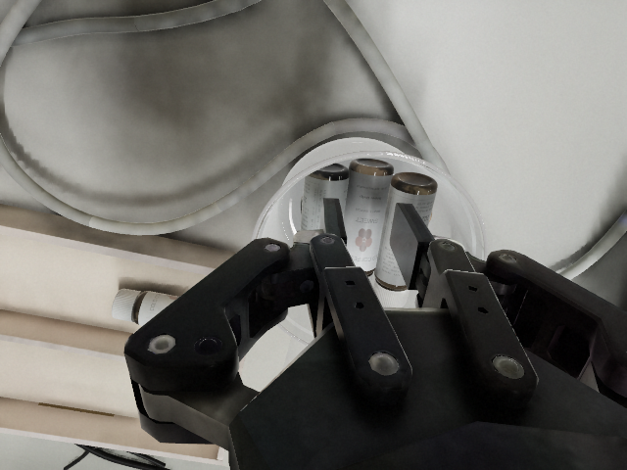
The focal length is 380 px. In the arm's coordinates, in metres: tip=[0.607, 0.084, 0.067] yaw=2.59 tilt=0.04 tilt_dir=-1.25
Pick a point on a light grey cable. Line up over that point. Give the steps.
Light grey cable: at (74, 28)
Spot straight below the gripper: (358, 198)
Gap right in the picture ≈ -0.152 m
Gap up in the picture ≈ 0.069 m
Picture right, in the arm's axes = (cos(yaw), sin(yaw)) = (cos(2.59), sin(2.59)) = (-0.852, 0.524)
Picture up, in the arm's axes = (-sin(yaw), cos(yaw)) = (-0.524, -0.852)
Move = gap right × picture right + gap up × picture up = -0.152 × (-0.852, 0.524) + 0.069 × (-0.524, -0.852) = (0.093, -0.138) m
New position = tip + move = (0.607, 0.084) + (0.093, -0.138) = (0.700, -0.054) m
Length of the move = √(0.093² + (-0.138)²) = 0.166 m
Already lined up (within 0.02 m)? 0.166 ≥ 0.02, so no
